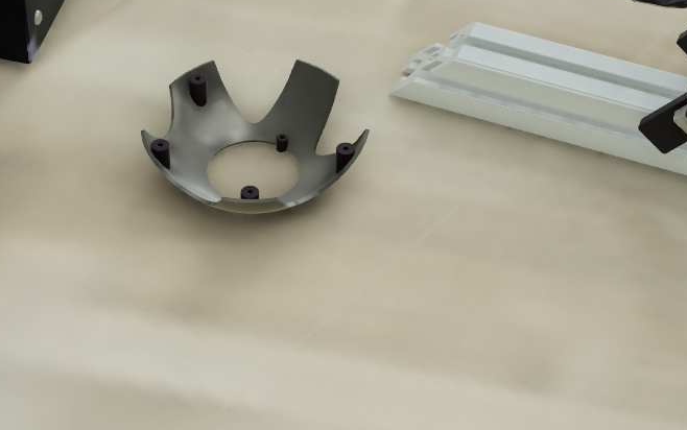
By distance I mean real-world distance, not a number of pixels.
### distance from pixel x=263, y=100 to pixel x=110, y=278?
Roughly 16 cm.

### distance from pixel x=669, y=385 to pixel x=3, y=372?
Roughly 32 cm.

### distance from pixel x=66, y=126 to pixel x=496, y=234?
Roughly 24 cm.

### Where along the depth axis is pixel x=110, y=278, counting from the camera?
Roughly 114 cm.

### How far is pixel x=263, y=100 from me, looking through this camera?
Roughly 124 cm.

### Tell me the distance between the camera and pixel x=3, y=372.
Roughly 109 cm.

### is pixel x=496, y=234 further away than 80 cm from cam
Write 1 for yes and 0 for no.
1

### Which is the closer of the two, pixel x=661, y=33 or pixel x=669, y=385?
Pixel x=669, y=385.

